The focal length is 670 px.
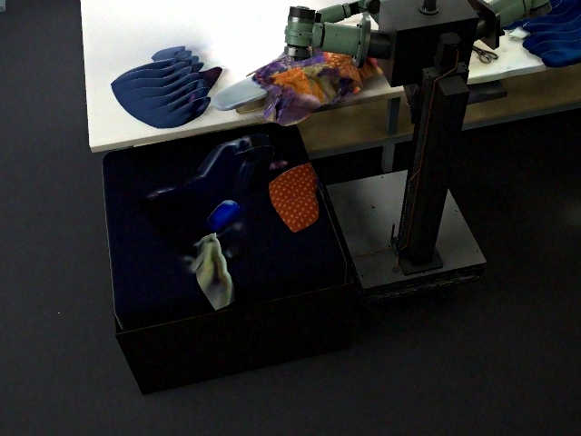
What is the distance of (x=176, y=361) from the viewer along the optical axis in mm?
2673

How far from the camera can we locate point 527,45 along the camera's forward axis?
9.467 feet

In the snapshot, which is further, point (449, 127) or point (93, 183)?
point (93, 183)

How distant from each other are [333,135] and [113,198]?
47.26 inches

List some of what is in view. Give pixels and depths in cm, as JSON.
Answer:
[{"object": "dark blue cloth", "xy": [192, 63], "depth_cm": 285.0}, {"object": "pale grey-blue rounded slab", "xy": [233, 94], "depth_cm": 262.5}, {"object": "pale green cloth", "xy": [216, 288], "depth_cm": 239.9}, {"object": "orange polka-dot cloth", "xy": [303, 208], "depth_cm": 262.6}]

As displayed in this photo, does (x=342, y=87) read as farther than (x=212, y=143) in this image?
No

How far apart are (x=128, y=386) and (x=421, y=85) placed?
1.731 meters

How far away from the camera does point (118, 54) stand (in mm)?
2972

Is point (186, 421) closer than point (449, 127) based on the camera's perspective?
No

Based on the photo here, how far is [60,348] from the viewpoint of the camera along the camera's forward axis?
2.975 m

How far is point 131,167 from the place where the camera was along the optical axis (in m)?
2.832

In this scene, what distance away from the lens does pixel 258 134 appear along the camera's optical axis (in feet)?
9.061

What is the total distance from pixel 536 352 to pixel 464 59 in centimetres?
137.1

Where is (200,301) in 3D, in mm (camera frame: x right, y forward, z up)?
(-327, 2434, -301)

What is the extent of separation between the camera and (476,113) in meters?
3.469

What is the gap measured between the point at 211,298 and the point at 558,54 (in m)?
1.776

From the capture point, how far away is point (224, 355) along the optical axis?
2.729m

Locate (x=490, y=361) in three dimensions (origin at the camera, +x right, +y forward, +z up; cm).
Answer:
(85.4, 286.8, -61.0)
